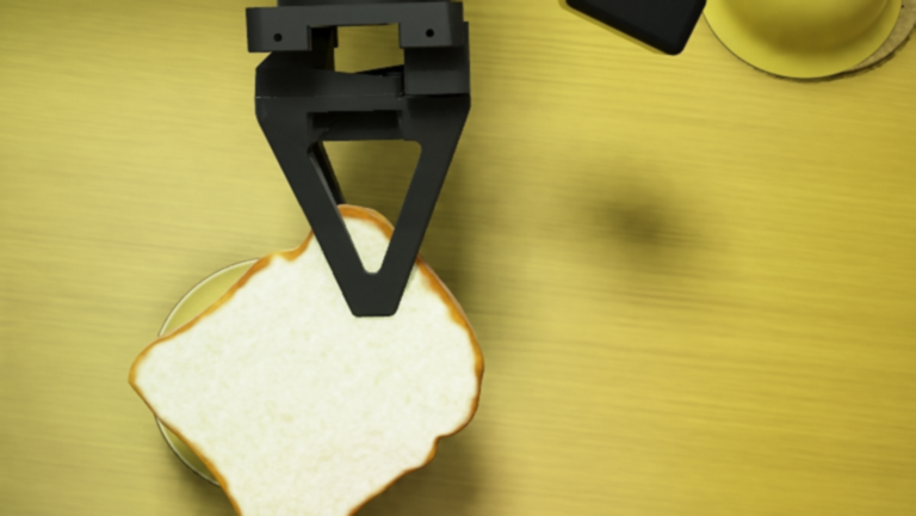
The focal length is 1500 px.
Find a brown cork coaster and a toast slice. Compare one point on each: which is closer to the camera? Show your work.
Brown cork coaster: pixel (892, 41), depth ~ 65.6 cm
Toast slice: pixel (278, 394), depth ~ 50.4 cm
Depths: 50.4 < 65.6
Answer: toast slice
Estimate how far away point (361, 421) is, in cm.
50.4
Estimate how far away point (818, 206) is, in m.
0.637
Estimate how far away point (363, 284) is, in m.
0.494
